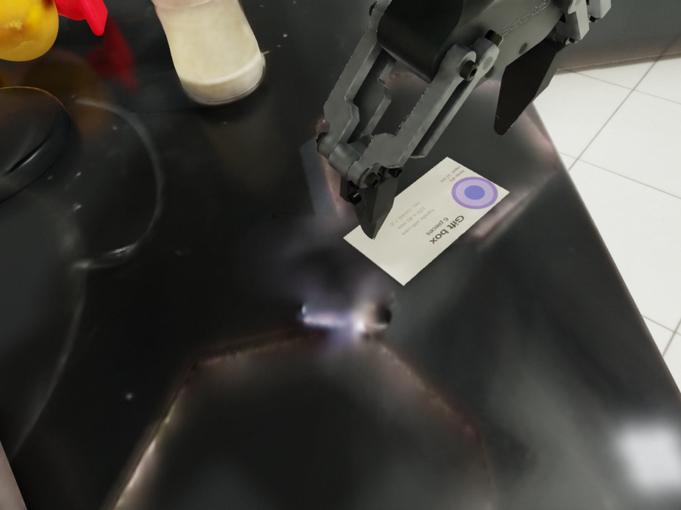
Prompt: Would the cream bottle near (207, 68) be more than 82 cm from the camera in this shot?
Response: No

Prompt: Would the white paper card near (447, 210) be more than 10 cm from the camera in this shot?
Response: Yes

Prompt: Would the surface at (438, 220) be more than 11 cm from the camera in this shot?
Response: Yes

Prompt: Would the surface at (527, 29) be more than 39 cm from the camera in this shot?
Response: No

